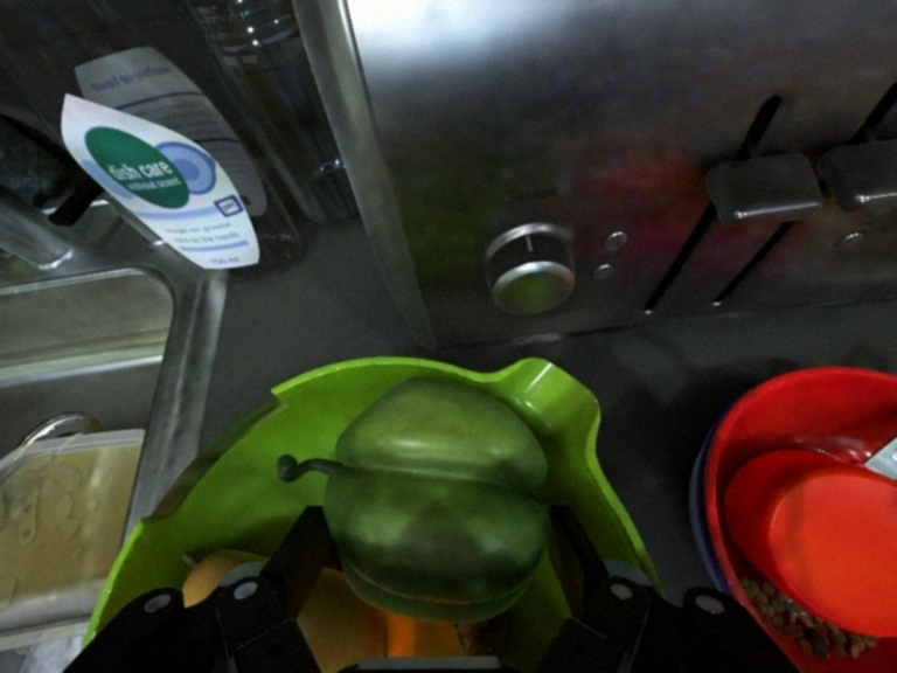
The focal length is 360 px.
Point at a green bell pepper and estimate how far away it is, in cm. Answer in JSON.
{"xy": [450, 455], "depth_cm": 11.8}
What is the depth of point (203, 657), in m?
0.091
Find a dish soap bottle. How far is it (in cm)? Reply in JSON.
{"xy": [182, 160], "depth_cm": 18.5}
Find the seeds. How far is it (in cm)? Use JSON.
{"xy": [818, 636], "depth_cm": 15.4}
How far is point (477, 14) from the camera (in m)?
0.085
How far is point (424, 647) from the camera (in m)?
0.131
